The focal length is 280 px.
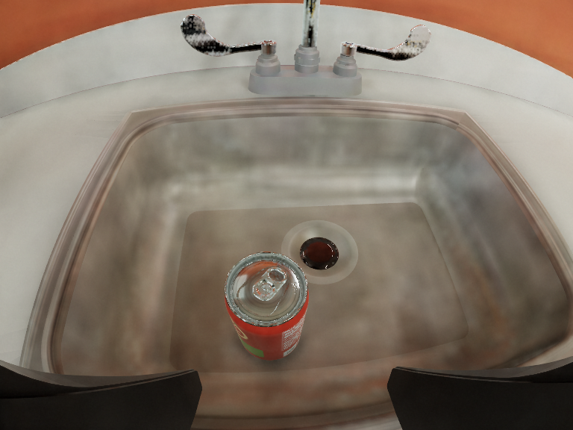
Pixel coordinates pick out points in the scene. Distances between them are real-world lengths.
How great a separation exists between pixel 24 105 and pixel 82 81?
0.17 meters

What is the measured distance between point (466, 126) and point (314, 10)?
9.49 inches

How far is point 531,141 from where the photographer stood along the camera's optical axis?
0.32 meters

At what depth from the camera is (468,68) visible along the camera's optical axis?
1.345 ft

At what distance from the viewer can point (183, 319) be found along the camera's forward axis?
0.26 meters

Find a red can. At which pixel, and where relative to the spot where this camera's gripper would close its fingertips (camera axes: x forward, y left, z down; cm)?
(267,303), offset (8.0, 1.5, -0.7)

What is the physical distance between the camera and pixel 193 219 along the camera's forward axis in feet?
1.13

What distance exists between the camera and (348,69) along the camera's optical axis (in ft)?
1.06

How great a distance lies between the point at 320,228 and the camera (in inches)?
13.64

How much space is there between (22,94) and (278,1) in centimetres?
51.6

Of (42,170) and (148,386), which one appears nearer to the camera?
(148,386)

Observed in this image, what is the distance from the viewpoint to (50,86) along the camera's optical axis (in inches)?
14.18

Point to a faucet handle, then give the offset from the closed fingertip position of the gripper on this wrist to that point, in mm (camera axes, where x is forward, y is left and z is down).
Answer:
(213, 45), offset (192, 90, -260)

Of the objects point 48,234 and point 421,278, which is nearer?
point 48,234

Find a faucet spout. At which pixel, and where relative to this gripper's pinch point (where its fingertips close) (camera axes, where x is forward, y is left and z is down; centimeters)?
(307, 31), offset (20.0, -2.2, -28.3)

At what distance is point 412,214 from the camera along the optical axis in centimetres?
36.0

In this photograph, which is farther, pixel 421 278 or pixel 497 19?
pixel 497 19

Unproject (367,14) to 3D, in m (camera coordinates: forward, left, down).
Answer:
(0.348, -0.124, -0.307)

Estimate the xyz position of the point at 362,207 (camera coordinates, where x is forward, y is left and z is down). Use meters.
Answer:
(0.365, -0.100, -0.009)

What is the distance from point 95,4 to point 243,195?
15.87 inches
